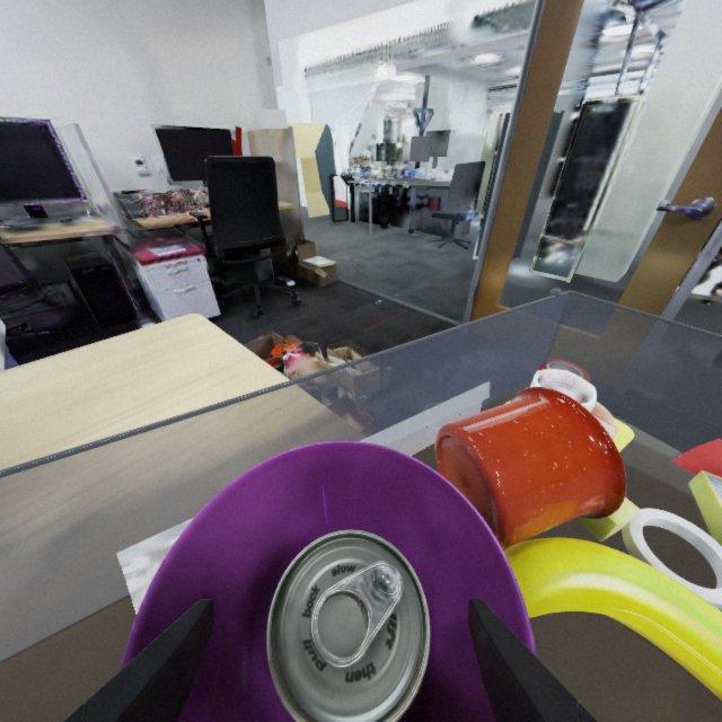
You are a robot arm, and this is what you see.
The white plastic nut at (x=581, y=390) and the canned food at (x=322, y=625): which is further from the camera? the white plastic nut
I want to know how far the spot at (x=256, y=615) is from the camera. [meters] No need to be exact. 0.16 meters
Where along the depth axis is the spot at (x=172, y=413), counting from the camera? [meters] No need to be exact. 0.31 meters
